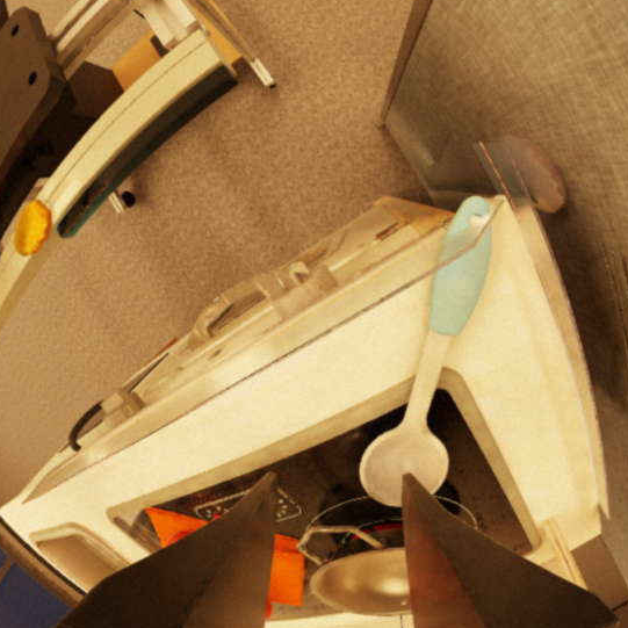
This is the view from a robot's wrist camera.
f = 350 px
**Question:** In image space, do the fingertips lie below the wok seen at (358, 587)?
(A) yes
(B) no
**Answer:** (B)

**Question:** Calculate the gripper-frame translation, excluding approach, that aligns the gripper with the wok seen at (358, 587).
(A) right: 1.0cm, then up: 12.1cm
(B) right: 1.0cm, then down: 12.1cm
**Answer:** (B)

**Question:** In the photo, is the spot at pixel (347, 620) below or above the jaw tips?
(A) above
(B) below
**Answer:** (B)

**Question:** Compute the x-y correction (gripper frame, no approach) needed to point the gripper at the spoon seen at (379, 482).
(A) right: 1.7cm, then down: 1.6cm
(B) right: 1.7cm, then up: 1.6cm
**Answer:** (A)

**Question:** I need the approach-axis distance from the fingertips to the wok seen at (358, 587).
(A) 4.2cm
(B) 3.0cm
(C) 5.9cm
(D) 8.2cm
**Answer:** (D)

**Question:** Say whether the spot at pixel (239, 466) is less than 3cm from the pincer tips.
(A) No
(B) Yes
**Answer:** (A)

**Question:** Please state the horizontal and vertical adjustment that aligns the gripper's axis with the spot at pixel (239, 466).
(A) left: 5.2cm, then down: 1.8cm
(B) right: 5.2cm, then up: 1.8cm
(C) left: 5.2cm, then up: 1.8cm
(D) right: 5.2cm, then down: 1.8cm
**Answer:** (A)

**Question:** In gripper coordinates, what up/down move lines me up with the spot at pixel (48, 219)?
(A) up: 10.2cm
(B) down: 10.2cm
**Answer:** (A)

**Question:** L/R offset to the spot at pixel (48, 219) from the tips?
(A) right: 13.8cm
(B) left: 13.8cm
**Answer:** (B)

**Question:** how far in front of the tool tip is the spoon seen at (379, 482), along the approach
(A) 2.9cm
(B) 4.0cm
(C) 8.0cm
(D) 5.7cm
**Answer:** (B)

